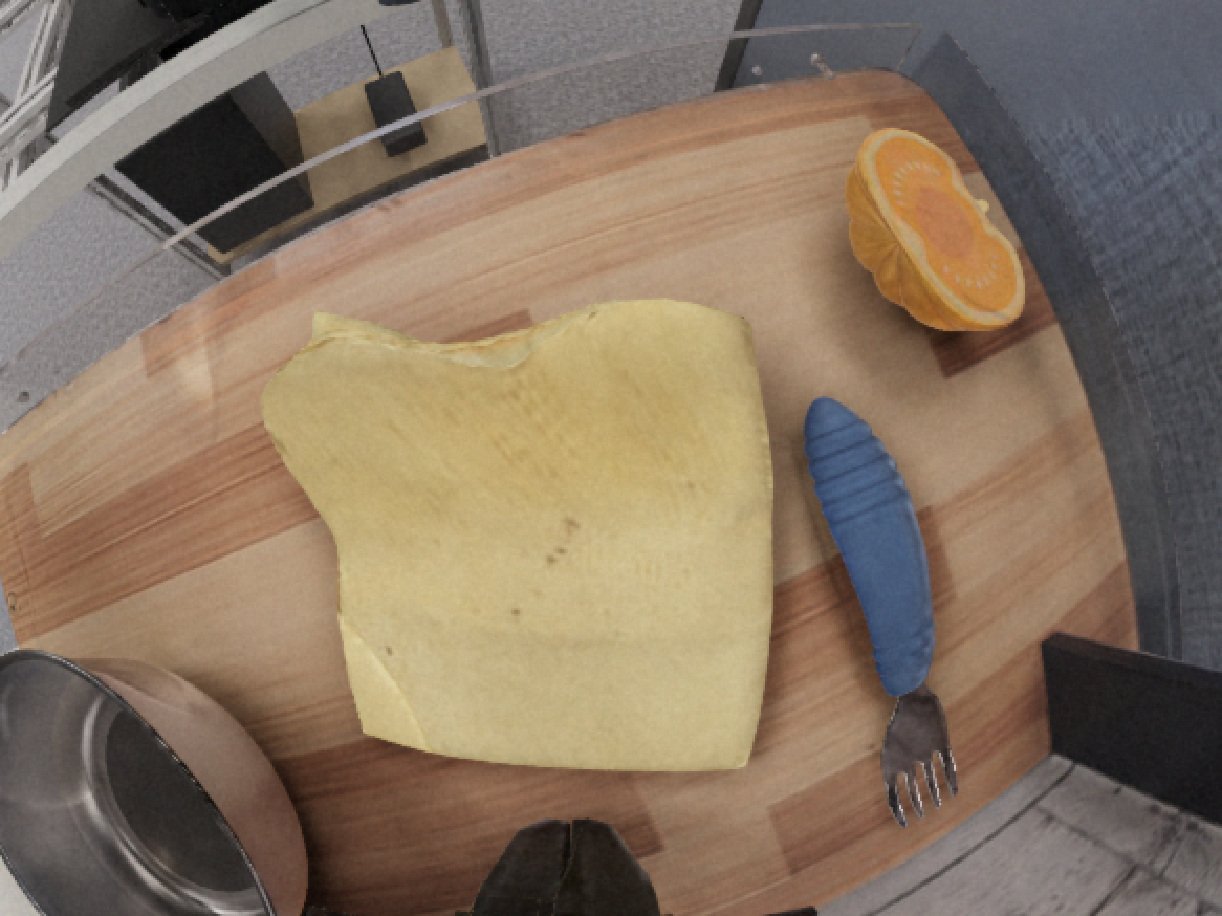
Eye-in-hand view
Compared to 200 mm, is the yellow napkin at (573, 525) wider?
=> nope
i need the depth for the metal bowl at (95, 820)
Use millimeters.
=> about 122 mm
how far apart the metal bowl at (95, 820) and the orange toy food at (887, 202)
Use millimeters.
=> about 309 mm
